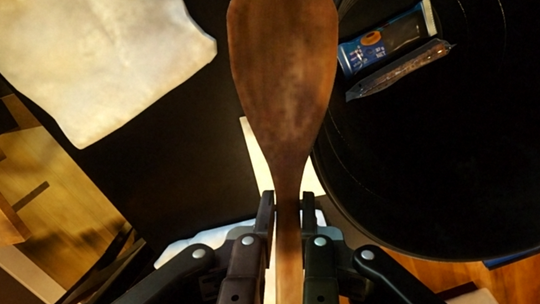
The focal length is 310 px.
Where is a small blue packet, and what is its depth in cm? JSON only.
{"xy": [351, 59], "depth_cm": 42.3}
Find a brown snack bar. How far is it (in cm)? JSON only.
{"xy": [411, 61], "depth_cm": 41.4}
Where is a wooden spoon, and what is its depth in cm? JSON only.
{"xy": [286, 13], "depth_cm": 12.5}
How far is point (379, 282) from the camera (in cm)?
11.1
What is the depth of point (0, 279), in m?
1.36
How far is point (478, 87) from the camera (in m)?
0.38
